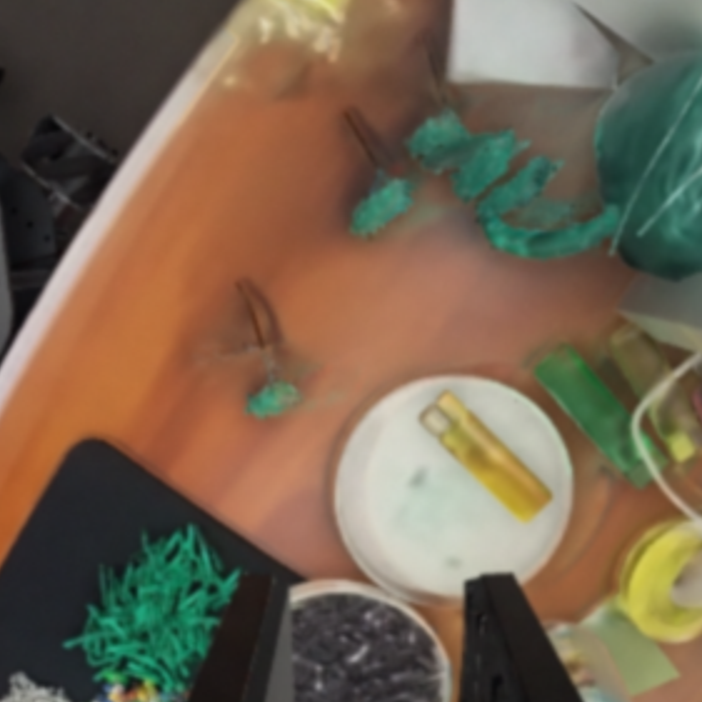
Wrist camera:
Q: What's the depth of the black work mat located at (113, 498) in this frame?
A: 37.2cm
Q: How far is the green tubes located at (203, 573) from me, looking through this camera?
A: 37.1cm
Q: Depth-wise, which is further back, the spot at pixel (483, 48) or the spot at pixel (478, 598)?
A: the spot at pixel (483, 48)
